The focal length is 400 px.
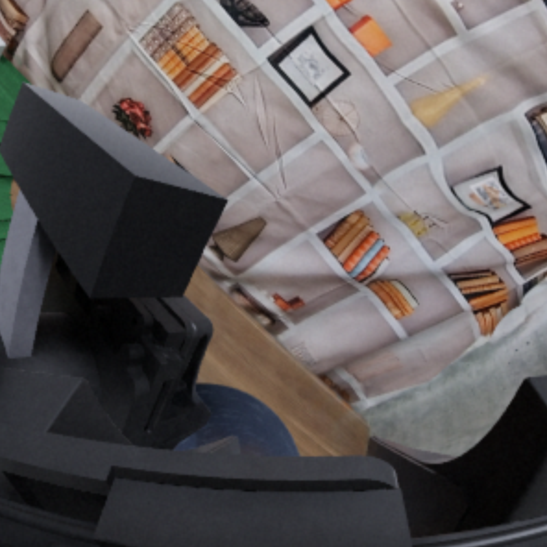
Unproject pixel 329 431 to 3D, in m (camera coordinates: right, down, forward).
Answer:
(0.131, 0.380, 0.911)

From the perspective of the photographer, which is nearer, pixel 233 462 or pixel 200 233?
pixel 233 462

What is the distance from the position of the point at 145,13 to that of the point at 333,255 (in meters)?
0.599

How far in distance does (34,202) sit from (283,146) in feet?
2.152

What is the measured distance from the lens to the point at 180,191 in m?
0.074

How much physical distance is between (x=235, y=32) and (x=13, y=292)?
644 mm

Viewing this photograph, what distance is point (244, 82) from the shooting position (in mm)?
644

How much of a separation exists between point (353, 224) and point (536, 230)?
0.385 metres

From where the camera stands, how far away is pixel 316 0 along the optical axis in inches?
21.30

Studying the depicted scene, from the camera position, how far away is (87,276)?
0.072 meters

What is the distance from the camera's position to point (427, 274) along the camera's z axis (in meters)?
0.793

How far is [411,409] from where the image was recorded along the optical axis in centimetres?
99.3

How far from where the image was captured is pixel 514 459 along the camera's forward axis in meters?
0.046

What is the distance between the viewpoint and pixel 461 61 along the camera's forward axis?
0.552 meters

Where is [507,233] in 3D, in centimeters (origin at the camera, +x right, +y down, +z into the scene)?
(47.0, -8.2, 71.5)

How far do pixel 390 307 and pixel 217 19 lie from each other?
2.256 ft

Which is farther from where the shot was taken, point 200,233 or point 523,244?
point 523,244

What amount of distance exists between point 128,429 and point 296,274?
2.391 ft

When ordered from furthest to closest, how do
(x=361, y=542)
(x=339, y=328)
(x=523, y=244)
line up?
1. (x=339, y=328)
2. (x=523, y=244)
3. (x=361, y=542)

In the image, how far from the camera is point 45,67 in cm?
67.8

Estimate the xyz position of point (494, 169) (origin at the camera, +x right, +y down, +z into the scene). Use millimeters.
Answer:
(395, -191, 634)

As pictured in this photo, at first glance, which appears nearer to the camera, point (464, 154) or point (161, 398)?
point (161, 398)

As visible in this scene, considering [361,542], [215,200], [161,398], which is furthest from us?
[161,398]
